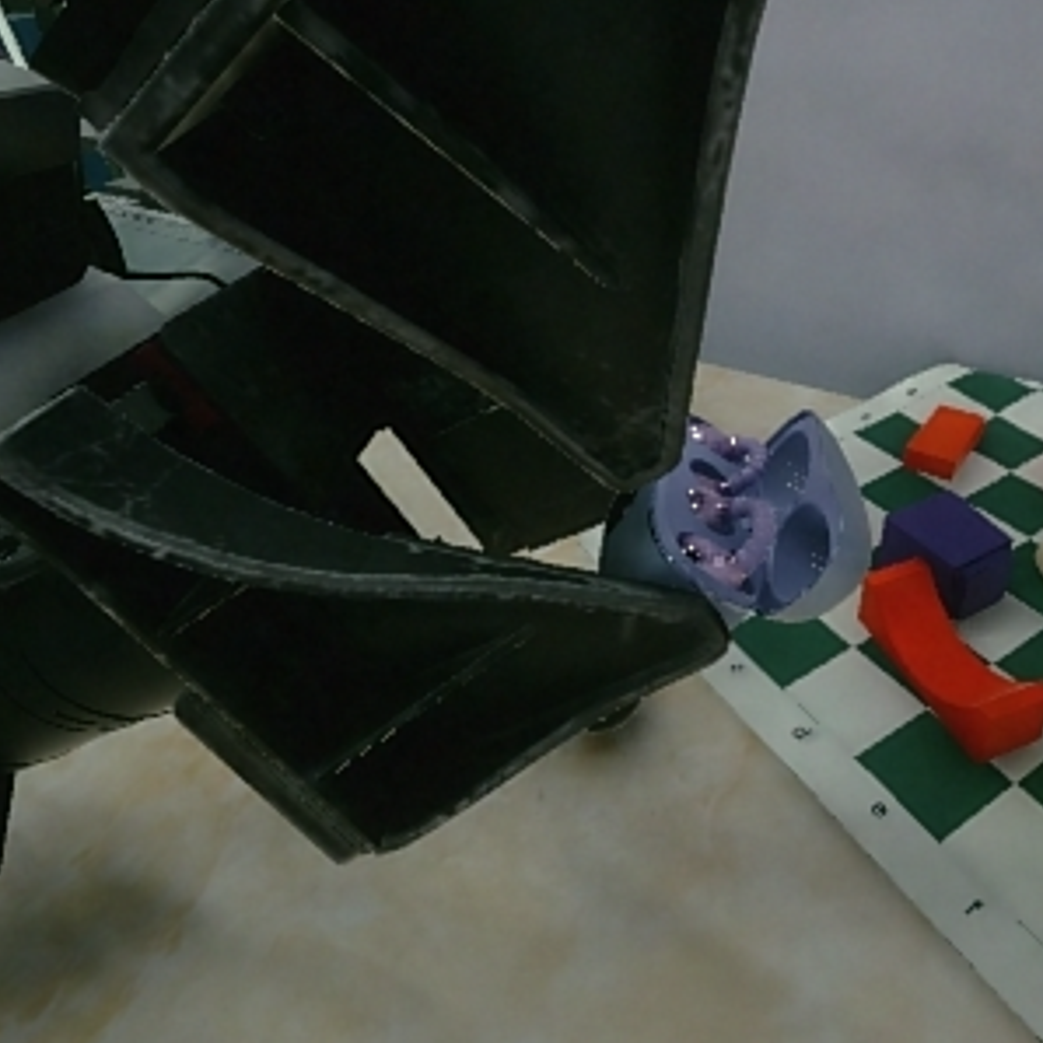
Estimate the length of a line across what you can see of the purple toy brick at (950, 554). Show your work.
True size ≈ 5.3 cm
Edges: (891, 514), (1004, 590)
Size in the image = sqrt((1004 - 891)^2 + (590 - 514)^2) = 136 px
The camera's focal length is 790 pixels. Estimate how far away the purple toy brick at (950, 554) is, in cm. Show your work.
Distance = focal length * true size / size in the image = 790 * 5.3 / 136 = 30.8 cm
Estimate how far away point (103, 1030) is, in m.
0.23
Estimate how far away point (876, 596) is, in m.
0.31
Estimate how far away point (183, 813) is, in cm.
28.2
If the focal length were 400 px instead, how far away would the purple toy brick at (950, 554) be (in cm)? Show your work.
Distance = focal length * true size / size in the image = 400 * 5.3 / 136 = 15.6 cm
